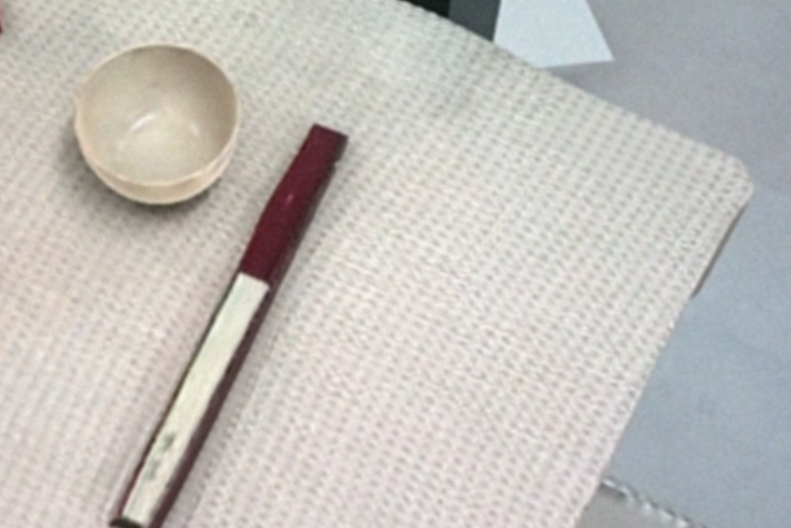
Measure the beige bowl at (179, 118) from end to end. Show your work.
Physical span ≈ 11.6 cm
Edge pixels: (74, 122), (240, 122)
Span in pixels = 240 − 74 = 166 px
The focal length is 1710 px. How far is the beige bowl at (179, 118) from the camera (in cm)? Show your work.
Depth = focal length × physical span ÷ span in pixels = 1710 × 11.6 ÷ 166 = 119.5 cm
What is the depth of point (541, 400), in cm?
116.1
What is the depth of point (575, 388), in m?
1.165
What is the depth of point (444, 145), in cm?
124.8
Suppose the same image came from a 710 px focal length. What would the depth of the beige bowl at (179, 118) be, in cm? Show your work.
Depth = focal length × physical span ÷ span in pixels = 710 × 11.6 ÷ 166 = 49.6 cm
